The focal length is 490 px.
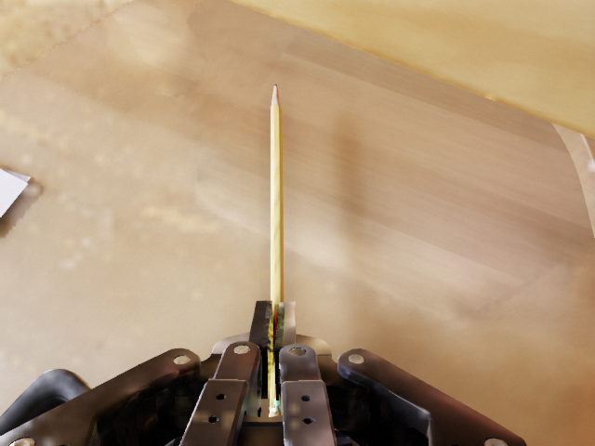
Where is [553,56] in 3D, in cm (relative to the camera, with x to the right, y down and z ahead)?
(4.5, -2.9, 8.6)

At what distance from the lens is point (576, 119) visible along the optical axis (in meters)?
0.096

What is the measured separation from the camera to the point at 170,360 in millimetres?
150

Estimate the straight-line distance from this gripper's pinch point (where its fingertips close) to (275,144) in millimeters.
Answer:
86

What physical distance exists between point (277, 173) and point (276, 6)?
5.03 inches

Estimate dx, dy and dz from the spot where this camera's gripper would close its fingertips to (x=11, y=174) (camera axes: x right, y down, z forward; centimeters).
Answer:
(-14.3, -6.7, 5.9)

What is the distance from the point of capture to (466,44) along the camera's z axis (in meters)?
0.092

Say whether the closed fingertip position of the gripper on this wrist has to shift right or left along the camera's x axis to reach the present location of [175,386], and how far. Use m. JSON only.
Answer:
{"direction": "left", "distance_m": 0.028}

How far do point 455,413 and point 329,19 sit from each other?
0.100 metres

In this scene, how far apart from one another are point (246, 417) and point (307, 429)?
0.067ft

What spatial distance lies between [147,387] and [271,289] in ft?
0.262

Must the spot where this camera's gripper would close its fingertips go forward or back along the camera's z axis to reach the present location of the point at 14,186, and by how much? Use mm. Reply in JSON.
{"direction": "forward", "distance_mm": 51}

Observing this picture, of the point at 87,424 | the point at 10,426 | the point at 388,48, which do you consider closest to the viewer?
the point at 388,48

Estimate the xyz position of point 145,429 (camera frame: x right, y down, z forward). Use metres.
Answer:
(-0.046, 0.062, 0.148)

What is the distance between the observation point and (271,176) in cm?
23.3

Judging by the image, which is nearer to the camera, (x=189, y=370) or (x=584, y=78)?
(x=584, y=78)

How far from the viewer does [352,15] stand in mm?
99

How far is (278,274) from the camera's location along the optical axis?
0.690 feet

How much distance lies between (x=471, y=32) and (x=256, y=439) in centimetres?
10.3

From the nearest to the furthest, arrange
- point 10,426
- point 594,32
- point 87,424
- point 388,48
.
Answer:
1. point 594,32
2. point 388,48
3. point 87,424
4. point 10,426

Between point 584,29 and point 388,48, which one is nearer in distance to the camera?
point 584,29

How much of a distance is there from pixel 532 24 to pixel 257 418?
10.8cm

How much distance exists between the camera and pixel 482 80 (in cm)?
9.8

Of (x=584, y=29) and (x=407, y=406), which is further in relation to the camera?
(x=407, y=406)

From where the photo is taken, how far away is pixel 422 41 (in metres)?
0.096

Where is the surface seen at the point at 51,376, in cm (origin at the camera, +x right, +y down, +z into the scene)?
(-8.8, 5.5, 17.6)

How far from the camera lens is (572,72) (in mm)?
87
